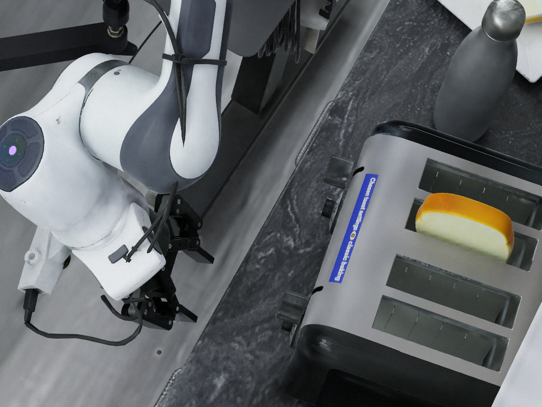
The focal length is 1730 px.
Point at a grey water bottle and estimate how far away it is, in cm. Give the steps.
Pixel: (467, 104)
Opposite edges: (447, 69), (505, 94)
Apparent size = √((505 − 447)² + (94 − 69)²) = 63 px
Actual size ≈ 6.9 cm
Distance from the camera = focal length × actual size / apparent size = 1730 × 6.9 / 63 = 189.5 cm
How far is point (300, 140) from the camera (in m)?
2.96
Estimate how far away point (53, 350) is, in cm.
277.4
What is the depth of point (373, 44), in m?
2.06
